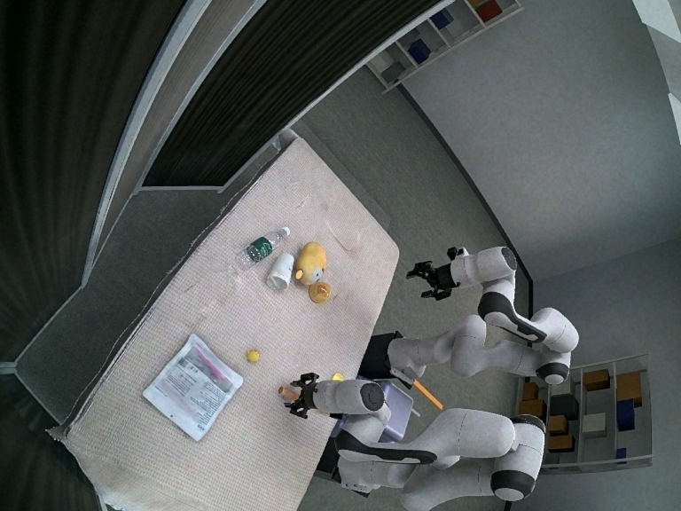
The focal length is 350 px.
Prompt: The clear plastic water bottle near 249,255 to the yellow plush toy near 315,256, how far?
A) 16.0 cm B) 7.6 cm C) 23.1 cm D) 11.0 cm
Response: C) 23.1 cm

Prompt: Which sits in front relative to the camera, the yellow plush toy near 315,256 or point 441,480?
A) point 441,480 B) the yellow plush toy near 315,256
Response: A) point 441,480

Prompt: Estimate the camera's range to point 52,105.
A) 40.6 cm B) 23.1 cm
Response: B) 23.1 cm

